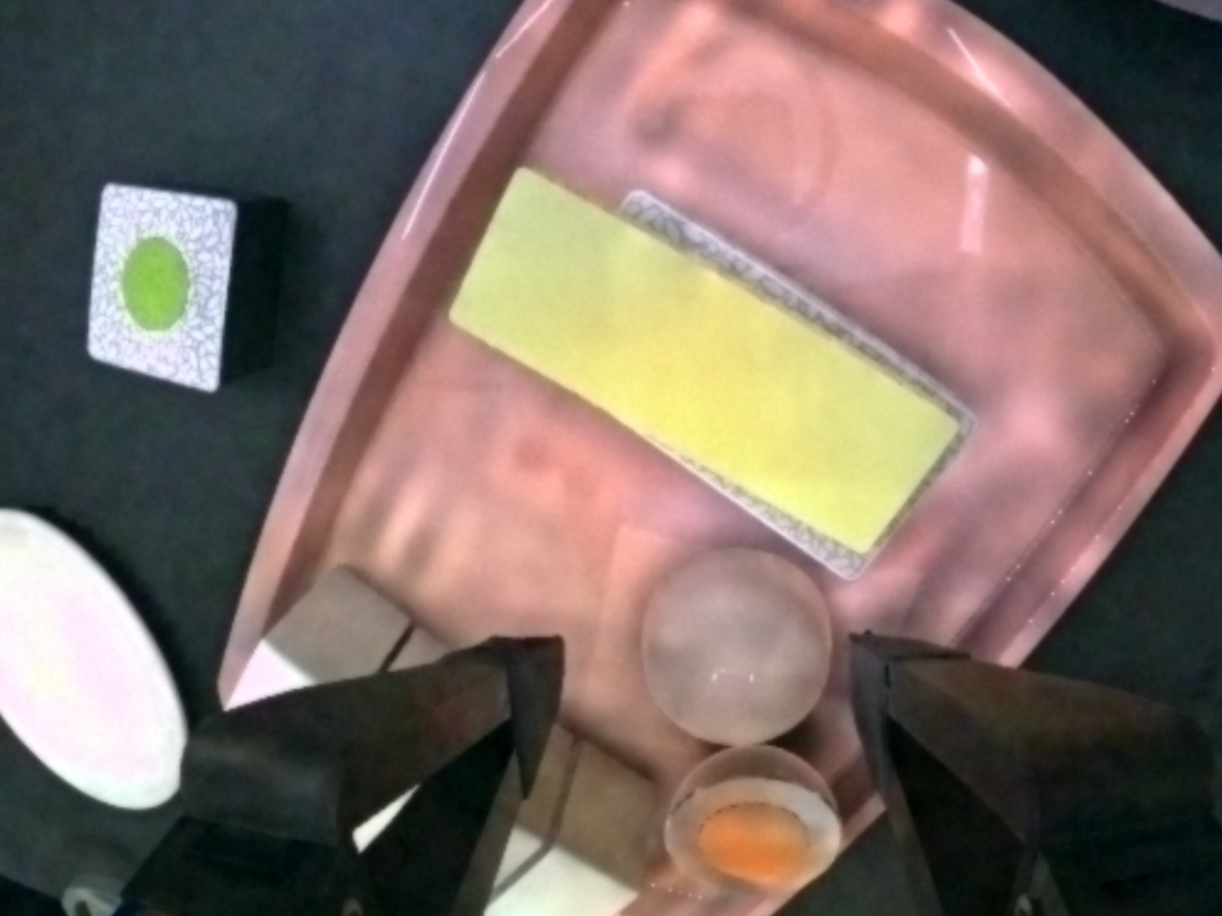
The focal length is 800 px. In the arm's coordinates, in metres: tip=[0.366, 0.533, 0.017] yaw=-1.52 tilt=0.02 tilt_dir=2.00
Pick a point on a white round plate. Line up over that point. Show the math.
White round plate: at (48, 591)
Where the gripper would land: (708, 594)
Offset right in the picture ≈ -0.189 m
Offset up in the picture ≈ -0.013 m
Picture right, in the arm's axes = (cos(yaw), sin(yaw)) = (cos(-1.52), sin(-1.52)) = (0.051, -0.999)
Picture up, in the arm's axes = (-sin(yaw), cos(yaw)) = (0.999, 0.051)
Move = offset right × picture right + offset up × picture up = -0.189 × (0.051, -0.999) + (-0.013) × (0.999, 0.051) = (-0.023, 0.188) m
Target = tip + move = (0.366, 0.533) + (-0.023, 0.188) = (0.343, 0.721) m
Distance to move = √((-0.023)² + 0.188²) = 0.189 m
Already lined up (within 0.02 m)? 0.189 ≥ 0.02, so no
